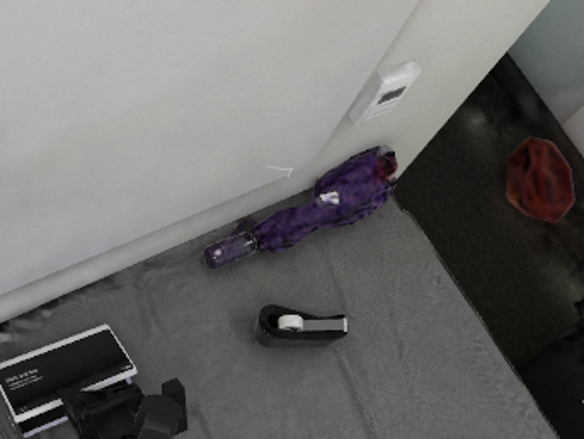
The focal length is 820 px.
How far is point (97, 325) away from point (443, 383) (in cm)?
63.3

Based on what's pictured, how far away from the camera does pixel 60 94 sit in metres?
0.825

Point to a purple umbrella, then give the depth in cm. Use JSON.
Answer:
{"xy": [363, 171], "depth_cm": 154.6}

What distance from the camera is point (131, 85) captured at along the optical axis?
0.888m

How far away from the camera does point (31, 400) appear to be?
121.1 cm

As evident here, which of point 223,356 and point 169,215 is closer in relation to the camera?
point 169,215

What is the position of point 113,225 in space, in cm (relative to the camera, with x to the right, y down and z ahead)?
(-26.2, 0.9, 120.8)

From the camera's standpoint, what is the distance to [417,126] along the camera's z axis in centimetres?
165.9

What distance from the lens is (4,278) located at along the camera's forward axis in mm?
1156

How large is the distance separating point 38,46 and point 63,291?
69.2 centimetres

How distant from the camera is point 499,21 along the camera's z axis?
137.3 centimetres

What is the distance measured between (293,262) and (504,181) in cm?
143.6

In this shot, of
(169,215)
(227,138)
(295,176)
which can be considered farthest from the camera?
(295,176)

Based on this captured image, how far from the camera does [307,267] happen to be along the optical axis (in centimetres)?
153.5

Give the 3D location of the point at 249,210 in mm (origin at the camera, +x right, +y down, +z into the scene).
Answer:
(-79, -17, 1526)

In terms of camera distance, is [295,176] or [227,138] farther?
[295,176]

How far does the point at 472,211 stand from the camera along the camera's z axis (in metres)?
2.661

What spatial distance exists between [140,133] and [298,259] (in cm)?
60.2
